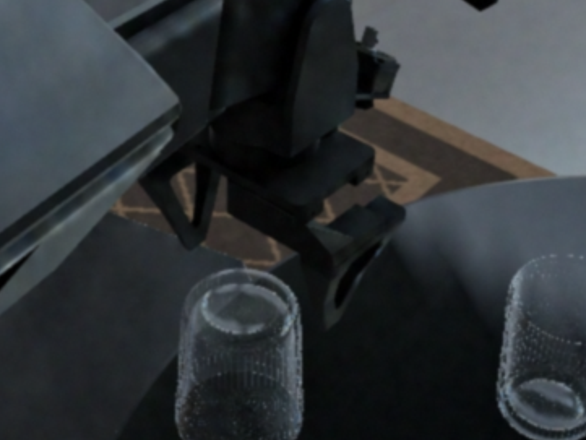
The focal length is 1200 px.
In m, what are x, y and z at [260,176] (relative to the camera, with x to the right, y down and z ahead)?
(-0.016, -0.022, 0.601)

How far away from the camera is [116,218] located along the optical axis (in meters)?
1.195

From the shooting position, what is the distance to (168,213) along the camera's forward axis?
2.224 feet

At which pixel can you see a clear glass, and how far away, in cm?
[554,364], 69.6 cm

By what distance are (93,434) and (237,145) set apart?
0.464 metres

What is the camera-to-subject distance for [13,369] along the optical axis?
1040mm

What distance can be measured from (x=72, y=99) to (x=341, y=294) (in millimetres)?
321

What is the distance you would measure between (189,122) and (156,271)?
0.653 m

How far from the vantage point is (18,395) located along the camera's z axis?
40.09 inches

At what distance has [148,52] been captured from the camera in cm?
43.9

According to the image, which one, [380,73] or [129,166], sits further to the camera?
[380,73]

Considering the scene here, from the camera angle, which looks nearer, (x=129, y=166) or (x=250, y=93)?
(x=129, y=166)

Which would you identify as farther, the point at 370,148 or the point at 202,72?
the point at 370,148

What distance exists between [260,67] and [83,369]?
1.842 ft

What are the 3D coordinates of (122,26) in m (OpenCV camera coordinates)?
(-0.060, -0.069, 0.428)

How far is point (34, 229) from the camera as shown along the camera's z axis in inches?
12.88

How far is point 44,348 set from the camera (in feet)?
3.477

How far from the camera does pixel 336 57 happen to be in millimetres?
573
